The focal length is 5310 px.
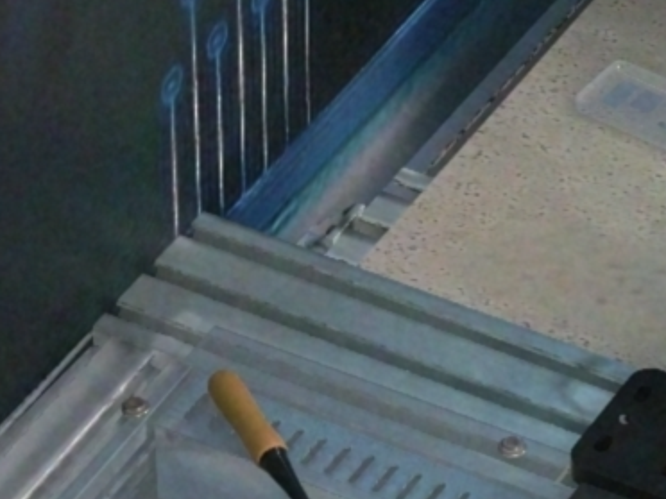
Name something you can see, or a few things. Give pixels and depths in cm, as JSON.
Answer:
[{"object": "tan handled screwdriver", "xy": [269, 453], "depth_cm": 216.1}]

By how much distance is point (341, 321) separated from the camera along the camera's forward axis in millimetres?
2247

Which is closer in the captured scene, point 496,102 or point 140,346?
point 140,346

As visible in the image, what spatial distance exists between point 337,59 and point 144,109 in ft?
0.580

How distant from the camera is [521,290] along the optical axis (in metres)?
2.262

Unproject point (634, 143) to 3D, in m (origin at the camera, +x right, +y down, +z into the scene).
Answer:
(0.133, -0.046, 2.338)

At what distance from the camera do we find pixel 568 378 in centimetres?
221.7

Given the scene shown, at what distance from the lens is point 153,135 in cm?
223.7

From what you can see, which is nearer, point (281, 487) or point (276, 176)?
point (281, 487)

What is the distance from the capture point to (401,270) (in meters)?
2.273

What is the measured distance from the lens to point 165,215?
2274 millimetres

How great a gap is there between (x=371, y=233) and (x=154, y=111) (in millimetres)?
153

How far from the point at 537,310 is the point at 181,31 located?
0.631ft

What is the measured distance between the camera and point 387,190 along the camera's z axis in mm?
2395

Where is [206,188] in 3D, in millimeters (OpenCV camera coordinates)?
(-55, -26, 2301)

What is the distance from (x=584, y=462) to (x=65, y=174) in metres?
0.243

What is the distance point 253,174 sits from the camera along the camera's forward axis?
2.338m
